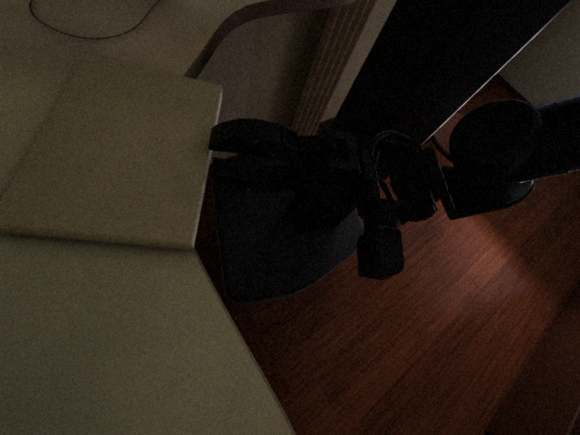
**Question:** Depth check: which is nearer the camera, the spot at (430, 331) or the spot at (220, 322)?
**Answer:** the spot at (220, 322)

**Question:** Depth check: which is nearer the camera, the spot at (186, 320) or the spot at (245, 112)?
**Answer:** the spot at (186, 320)

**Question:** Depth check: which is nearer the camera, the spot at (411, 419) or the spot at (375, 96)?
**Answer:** the spot at (375, 96)

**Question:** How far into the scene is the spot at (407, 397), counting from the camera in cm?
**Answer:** 108.3 centimetres

